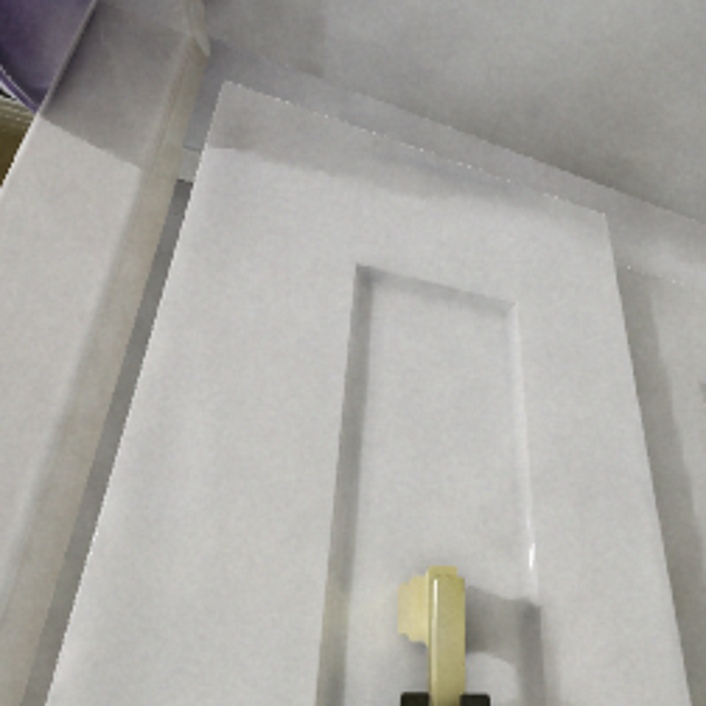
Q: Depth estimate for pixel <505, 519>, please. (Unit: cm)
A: approximately 13.0 cm
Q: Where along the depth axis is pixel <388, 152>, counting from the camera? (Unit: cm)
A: approximately 21.4 cm
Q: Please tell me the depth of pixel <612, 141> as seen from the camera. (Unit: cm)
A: approximately 28.2 cm
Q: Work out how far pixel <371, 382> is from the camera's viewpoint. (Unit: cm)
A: approximately 15.4 cm
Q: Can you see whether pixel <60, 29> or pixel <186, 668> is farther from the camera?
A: pixel <60, 29>
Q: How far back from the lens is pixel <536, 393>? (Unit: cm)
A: approximately 15.5 cm
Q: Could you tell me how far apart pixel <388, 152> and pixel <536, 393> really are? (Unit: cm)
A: approximately 12.4 cm
